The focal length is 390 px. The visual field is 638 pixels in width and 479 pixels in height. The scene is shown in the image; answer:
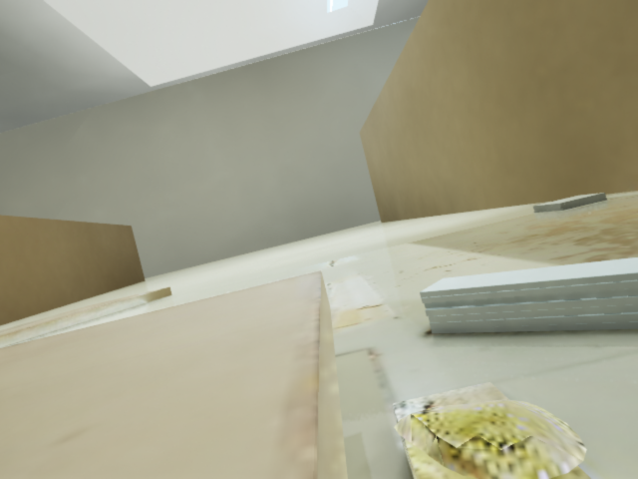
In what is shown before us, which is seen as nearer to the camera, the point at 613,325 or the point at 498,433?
the point at 498,433

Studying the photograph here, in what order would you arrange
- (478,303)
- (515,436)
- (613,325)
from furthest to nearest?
(478,303), (613,325), (515,436)

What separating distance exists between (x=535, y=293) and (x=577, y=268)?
2.3cm

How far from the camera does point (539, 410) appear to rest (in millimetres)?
80

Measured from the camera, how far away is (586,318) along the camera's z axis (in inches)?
6.09

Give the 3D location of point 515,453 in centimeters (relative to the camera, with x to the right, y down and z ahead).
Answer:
(3.2, 3.5, 6.6)

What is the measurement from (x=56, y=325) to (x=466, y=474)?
2.510ft

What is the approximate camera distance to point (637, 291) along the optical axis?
0.145m

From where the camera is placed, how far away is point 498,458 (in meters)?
0.065

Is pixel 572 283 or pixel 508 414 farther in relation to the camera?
pixel 572 283

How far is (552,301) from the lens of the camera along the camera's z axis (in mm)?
160

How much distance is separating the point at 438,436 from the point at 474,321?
118 millimetres

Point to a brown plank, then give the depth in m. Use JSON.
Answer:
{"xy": [72, 315], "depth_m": 0.673}

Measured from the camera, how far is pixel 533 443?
0.067 m

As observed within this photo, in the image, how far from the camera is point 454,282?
0.197 meters

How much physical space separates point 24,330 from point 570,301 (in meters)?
0.756

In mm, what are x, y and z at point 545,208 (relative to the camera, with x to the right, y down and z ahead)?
(374, -52, 665)

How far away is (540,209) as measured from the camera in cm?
68.2
